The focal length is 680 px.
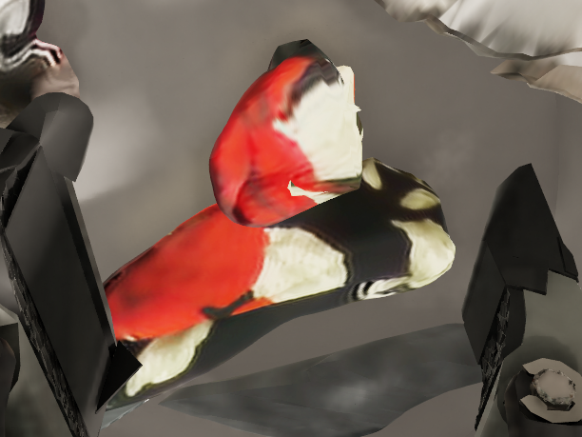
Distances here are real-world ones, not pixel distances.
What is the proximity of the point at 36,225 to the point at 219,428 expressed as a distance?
183mm

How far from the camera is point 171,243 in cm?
18.1

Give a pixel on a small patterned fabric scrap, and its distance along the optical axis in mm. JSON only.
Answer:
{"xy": [300, 138], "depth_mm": 151}

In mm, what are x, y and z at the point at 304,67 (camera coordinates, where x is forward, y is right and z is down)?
(151, 3, -34)

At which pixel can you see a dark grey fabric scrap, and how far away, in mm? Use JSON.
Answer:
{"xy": [312, 401], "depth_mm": 206}

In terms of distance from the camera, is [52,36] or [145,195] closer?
[52,36]

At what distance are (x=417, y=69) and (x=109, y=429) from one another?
17.7 centimetres

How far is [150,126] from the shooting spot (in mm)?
187

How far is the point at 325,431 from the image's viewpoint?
23.2 centimetres

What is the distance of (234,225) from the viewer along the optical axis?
176 mm

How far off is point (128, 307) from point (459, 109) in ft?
0.338

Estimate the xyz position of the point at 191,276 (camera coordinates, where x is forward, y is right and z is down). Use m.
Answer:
(0.177, -0.026, 0.015)

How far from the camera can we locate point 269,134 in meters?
0.151

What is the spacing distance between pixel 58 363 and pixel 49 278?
0.015 metres

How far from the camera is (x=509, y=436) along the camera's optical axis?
3.21 inches

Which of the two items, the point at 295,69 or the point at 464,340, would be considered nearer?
the point at 295,69

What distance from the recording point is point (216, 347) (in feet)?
0.590

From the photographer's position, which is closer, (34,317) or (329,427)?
(34,317)

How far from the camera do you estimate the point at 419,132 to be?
0.187 meters
